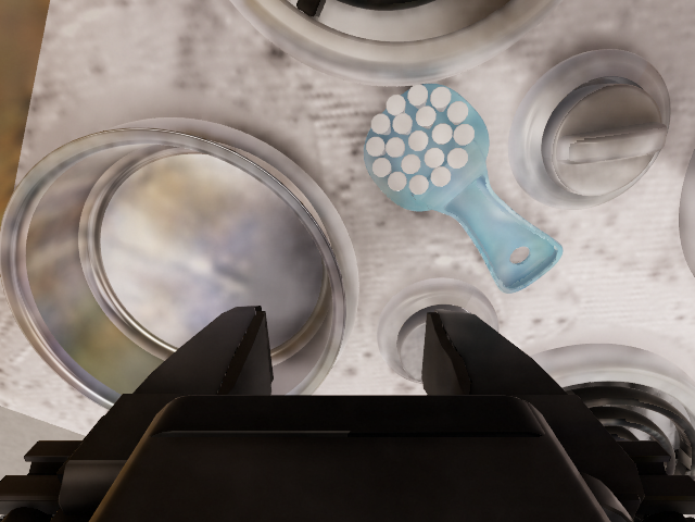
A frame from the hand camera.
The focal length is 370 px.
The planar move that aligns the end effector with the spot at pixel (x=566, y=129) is 7.1cm right and 5.0cm up.
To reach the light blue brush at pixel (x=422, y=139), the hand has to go right.
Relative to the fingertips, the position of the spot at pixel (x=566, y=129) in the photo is higher.
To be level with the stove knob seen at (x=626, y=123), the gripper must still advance 4.4cm.
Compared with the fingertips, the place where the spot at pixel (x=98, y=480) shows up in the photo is lower.
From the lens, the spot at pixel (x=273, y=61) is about 12.4cm away.
